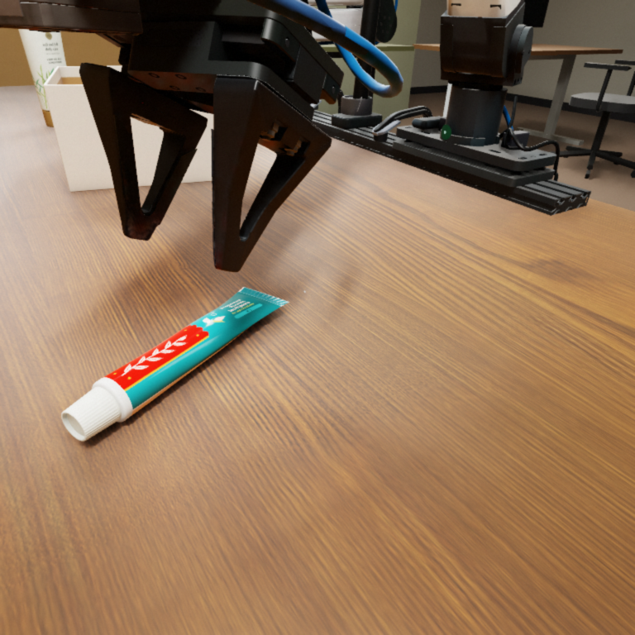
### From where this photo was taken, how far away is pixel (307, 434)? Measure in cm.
The camera is 22.3 cm from pixel (307, 434).

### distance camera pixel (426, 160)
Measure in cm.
Looks like 60.9 cm.

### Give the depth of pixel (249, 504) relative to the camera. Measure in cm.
I'd say 19.0 cm.

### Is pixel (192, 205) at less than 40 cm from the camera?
No

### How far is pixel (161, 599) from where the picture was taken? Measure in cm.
Looks like 15.9 cm.

